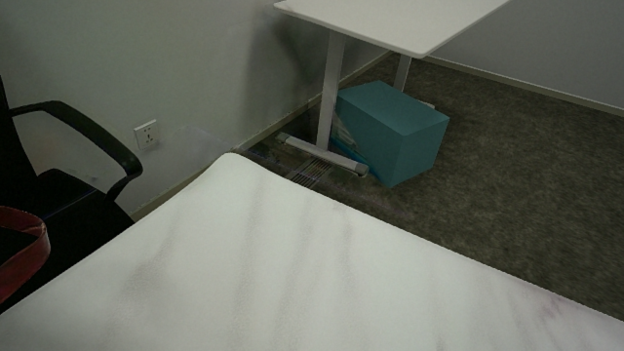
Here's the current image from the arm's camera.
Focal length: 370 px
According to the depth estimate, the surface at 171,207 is 20 inches from the camera.
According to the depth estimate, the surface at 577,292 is 53 inches from the camera.
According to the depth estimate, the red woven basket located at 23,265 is 9 inches from the camera.
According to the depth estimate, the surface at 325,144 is 72 inches from the camera.
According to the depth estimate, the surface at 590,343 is 16 inches from the camera.
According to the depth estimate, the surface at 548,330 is 16 inches from the camera.
